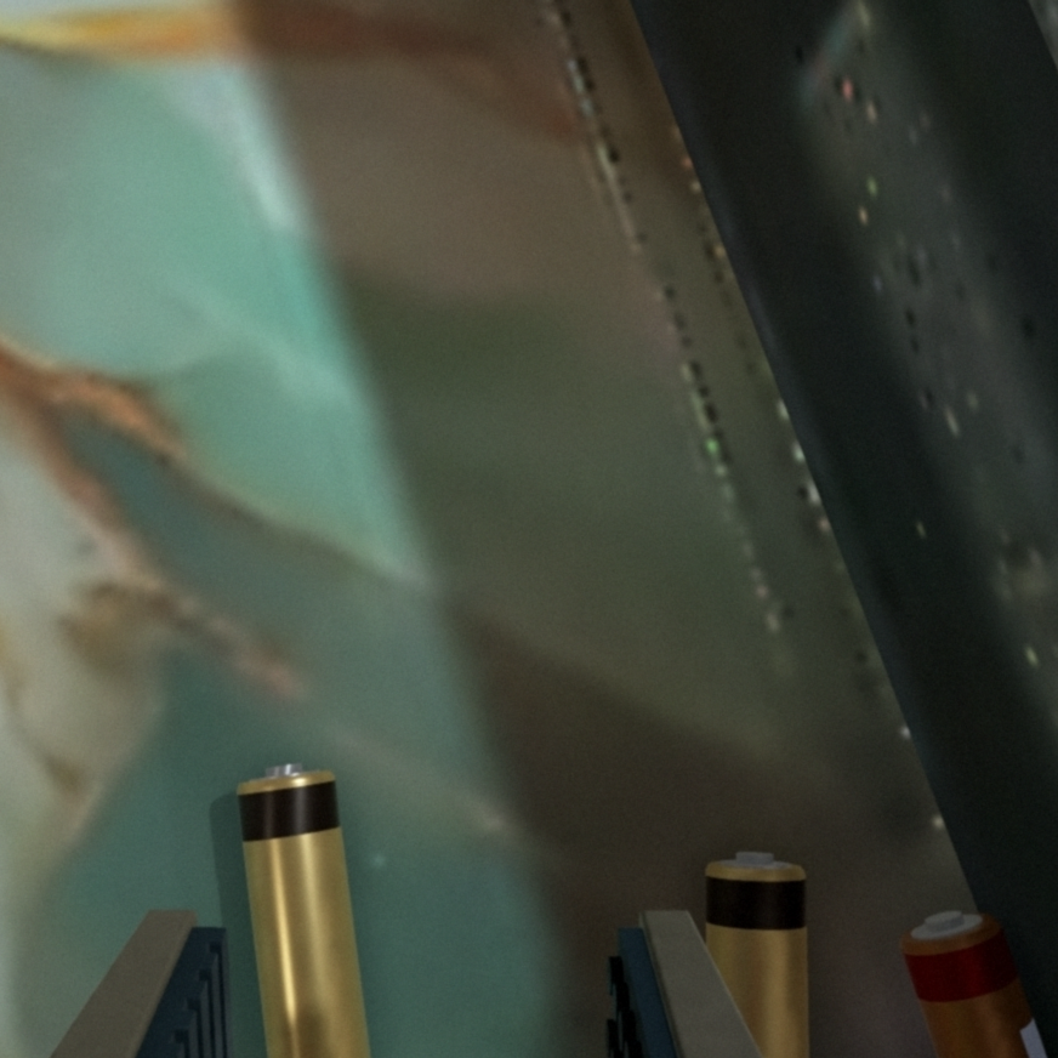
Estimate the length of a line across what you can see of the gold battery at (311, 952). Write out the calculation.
Actual span ≈ 1.4 cm
Opposite edges: (256, 960), (356, 947)
Span in pixels = √((356 - 256)² + (960 - 947)²) = 101 px
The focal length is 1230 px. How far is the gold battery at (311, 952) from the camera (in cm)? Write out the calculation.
Distance = focal length × actual span / span in pixels = 1230 × 1.4 / 101 = 17.0 cm
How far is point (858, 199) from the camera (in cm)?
14.4
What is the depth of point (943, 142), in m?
0.123
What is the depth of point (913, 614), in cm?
16.8
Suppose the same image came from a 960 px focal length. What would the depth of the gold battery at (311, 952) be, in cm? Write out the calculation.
Distance = focal length × actual span / span in pixels = 960 × 1.4 / 101 = 13.3 cm
